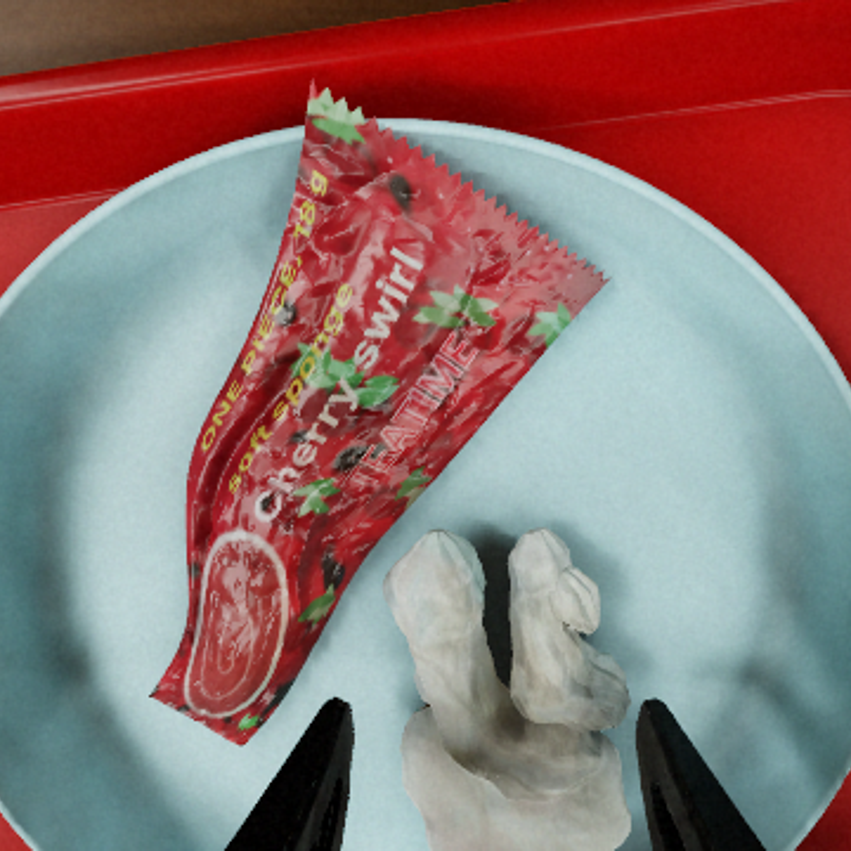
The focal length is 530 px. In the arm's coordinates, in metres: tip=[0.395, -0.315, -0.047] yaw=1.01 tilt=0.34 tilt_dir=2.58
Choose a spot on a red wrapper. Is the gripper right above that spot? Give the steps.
Red wrapper: pixel (310, 464)
Going straight down, the gripper lands at: (493, 690)
Gap right in the image ≈ -0.035 m
Gap up in the image ≈ 0.054 m
Image right, in the arm's axes = (cos(yaw), sin(yaw)) = (cos(1.01), sin(1.01)) = (0.532, 0.847)
Image up, in the arm's axes = (-sin(yaw), cos(yaw)) = (-0.847, 0.532)
Move = gap right · image right + gap up · image up = -0.035 · (0.532, 0.847) + 0.054 · (-0.847, 0.532) = (-0.064, -0.001) m
Goal = tip + move = (0.395, -0.315) + (-0.064, -0.001) = (0.331, -0.316) m
Length of the move = √((-0.064)² + (-0.001)²) = 0.064 m
Lined up (within 0.02 m)? 0.064 ≥ 0.02, so no
